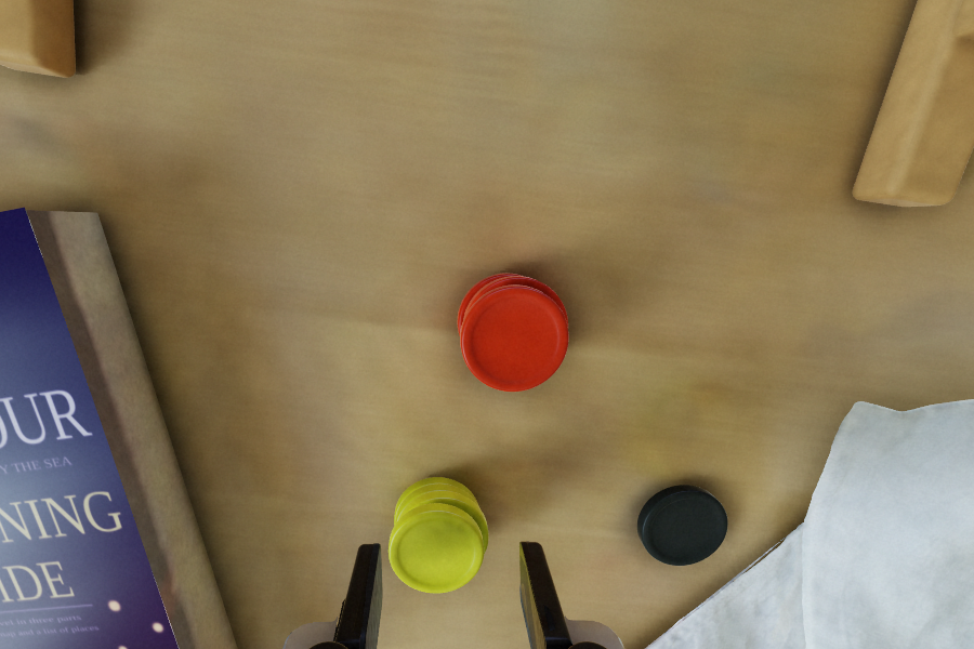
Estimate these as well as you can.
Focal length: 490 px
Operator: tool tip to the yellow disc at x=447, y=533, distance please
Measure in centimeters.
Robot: Measured at the fingertips, my distance to the yellow disc at x=447, y=533 is 1 cm.
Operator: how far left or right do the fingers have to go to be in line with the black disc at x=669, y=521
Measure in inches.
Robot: With respect to the gripper tips, the lateral displacement of the black disc at x=669, y=521 is 3 in right.
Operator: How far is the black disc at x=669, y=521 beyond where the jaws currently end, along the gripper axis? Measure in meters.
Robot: Projected onto the approach axis, the distance from the fingertips to the black disc at x=669, y=521 comes to 0.03 m.
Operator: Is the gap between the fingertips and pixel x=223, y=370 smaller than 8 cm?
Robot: no
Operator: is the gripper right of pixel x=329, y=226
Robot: yes
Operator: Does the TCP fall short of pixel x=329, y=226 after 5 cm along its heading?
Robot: no
